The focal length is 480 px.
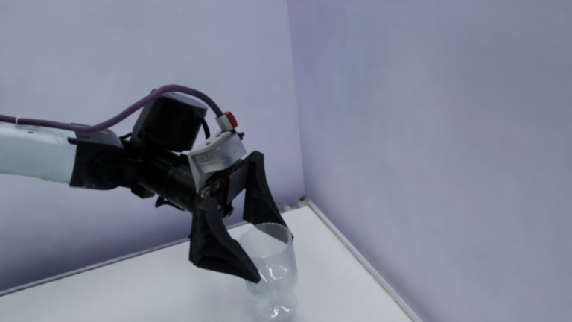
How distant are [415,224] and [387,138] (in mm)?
118

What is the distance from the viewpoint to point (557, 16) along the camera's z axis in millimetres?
359

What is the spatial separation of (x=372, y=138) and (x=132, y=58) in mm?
411

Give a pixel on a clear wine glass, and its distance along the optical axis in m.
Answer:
[263,252], 0.642 m

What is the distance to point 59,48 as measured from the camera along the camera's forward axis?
742mm

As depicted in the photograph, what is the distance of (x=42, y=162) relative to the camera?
525mm

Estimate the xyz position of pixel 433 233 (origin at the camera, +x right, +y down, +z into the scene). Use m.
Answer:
(0.181, 0.089, 0.589)

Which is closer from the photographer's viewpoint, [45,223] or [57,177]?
[57,177]

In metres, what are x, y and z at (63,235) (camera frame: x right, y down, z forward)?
(-0.396, 0.133, 0.858)

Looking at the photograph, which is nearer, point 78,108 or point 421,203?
point 421,203

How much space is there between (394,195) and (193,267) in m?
0.364

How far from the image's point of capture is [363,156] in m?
0.715

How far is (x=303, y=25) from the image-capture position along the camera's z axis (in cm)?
80.3

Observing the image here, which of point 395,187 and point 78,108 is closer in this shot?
point 395,187

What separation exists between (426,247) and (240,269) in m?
0.236

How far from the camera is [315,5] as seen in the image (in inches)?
29.20

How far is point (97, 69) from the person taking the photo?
77.4cm

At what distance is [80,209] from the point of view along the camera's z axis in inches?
33.50
